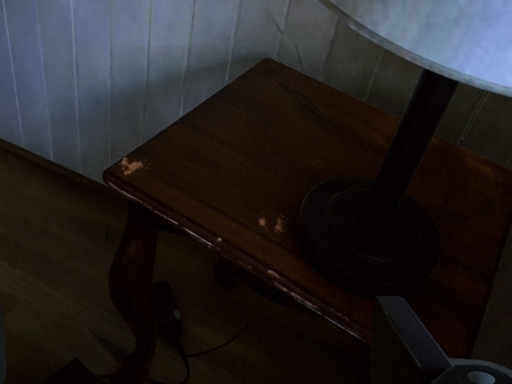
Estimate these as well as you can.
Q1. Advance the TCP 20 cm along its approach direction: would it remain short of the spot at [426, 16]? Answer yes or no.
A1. No.

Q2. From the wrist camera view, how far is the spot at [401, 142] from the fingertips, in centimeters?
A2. 37.9 cm.

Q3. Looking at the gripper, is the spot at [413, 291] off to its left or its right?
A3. Right.

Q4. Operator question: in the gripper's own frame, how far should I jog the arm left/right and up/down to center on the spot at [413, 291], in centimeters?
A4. Right by 17.2 cm, down by 13.0 cm.

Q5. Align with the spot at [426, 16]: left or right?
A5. Right.

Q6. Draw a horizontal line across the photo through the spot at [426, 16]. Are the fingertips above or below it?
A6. Below.

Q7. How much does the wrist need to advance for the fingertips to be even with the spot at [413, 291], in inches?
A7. 15.1 in.

